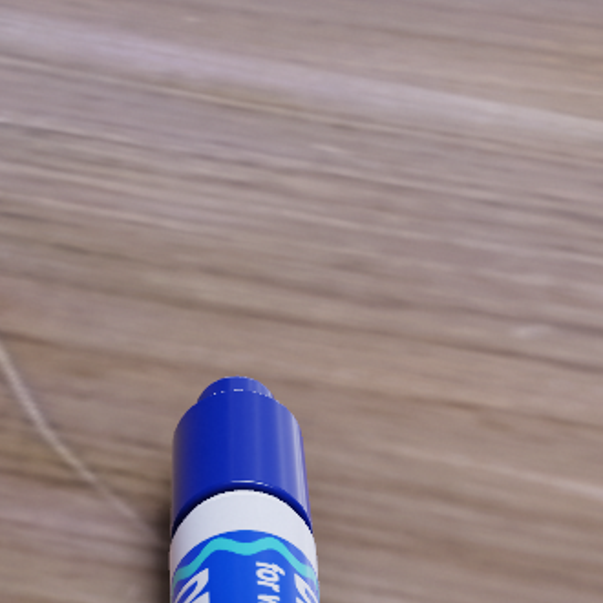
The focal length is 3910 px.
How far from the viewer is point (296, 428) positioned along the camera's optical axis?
50.3cm

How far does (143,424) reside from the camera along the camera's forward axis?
0.528m

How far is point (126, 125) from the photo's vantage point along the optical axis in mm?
604

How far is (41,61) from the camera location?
0.621 metres

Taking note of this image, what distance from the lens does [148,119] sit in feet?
1.989

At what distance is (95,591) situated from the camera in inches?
19.38

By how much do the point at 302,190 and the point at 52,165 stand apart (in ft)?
0.125

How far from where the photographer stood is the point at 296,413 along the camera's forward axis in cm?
53.3

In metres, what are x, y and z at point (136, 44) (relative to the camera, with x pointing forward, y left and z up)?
(0.629, 0.027, 0.041)

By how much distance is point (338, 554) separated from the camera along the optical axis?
50.4cm

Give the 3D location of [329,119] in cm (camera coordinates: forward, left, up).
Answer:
(61.1, -0.4, 2.8)

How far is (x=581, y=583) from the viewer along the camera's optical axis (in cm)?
50.2

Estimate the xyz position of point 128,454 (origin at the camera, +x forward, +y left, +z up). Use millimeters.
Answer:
(521, 23, -20)
